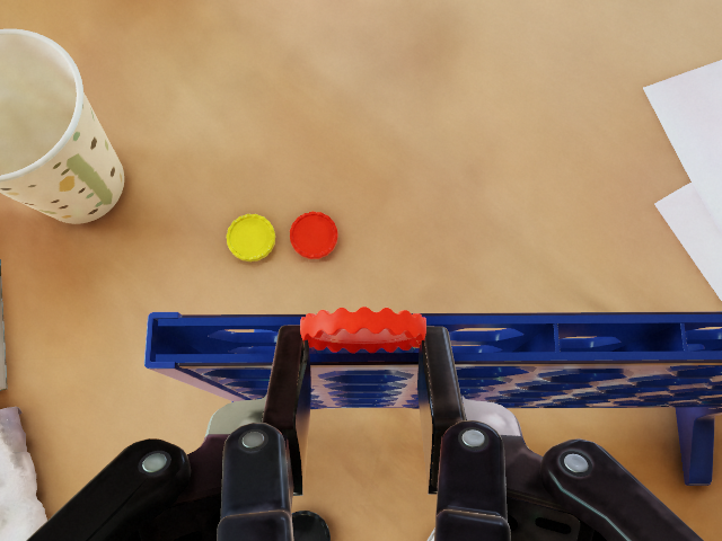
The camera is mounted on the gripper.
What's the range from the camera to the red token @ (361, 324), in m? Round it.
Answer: 0.15 metres
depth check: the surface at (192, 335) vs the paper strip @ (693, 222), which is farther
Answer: the paper strip @ (693, 222)
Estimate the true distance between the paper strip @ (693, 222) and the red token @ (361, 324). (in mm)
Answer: 369 millimetres
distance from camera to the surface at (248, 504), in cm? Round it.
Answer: 11 centimetres
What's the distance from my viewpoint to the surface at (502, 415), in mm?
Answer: 143 millimetres
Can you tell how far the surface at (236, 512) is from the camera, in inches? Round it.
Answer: 4 inches
